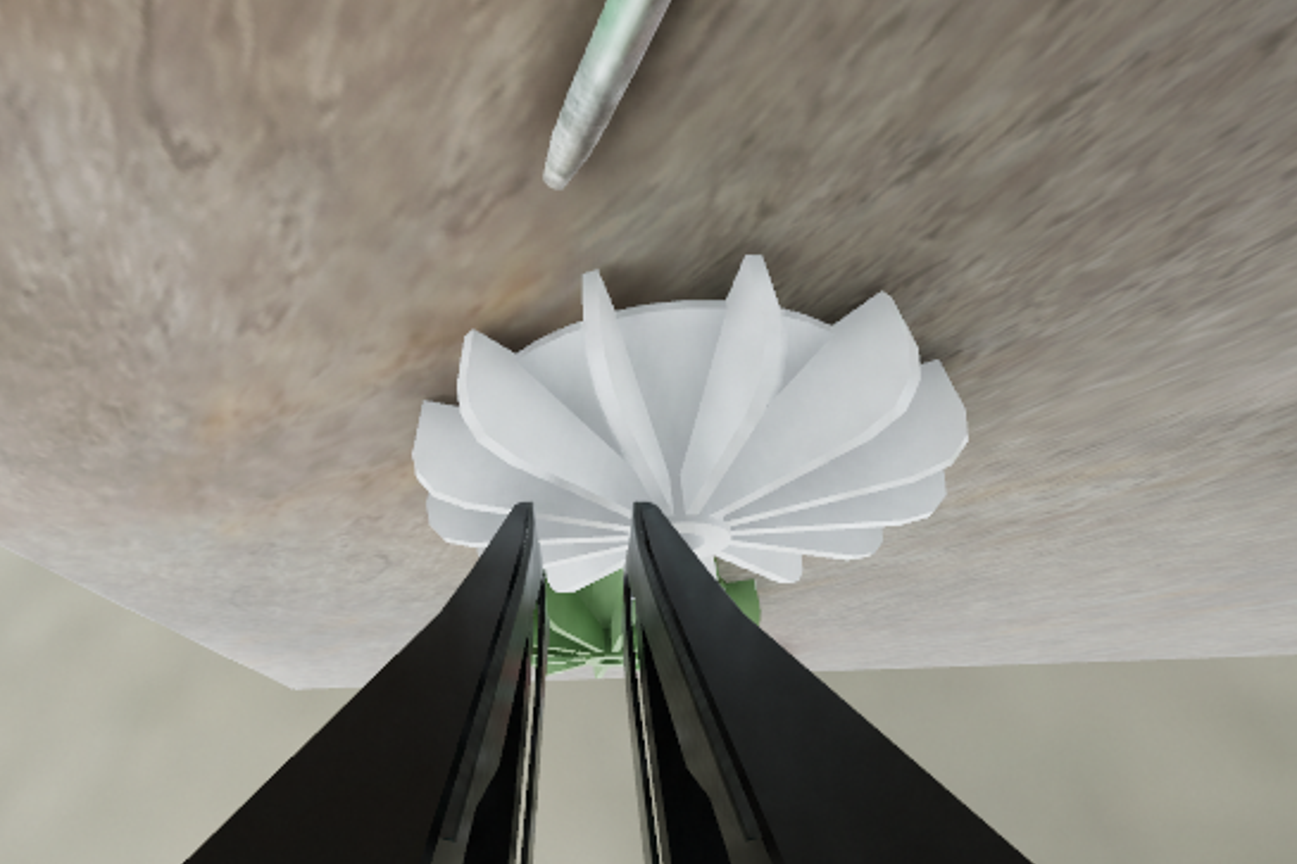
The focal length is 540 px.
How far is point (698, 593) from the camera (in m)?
0.066
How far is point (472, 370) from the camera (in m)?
0.084
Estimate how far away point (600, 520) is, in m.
0.102
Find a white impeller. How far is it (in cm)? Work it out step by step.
Location: (691, 434)
Edges: (416, 434), (965, 410)
Apparent size = sqrt((965 - 416)^2 + (434 - 410)^2) = 550 px
Actual size: about 9.6 cm
Distance = focal length * actual size / apparent size = 540 * 9.6 / 550 = 9.4 cm
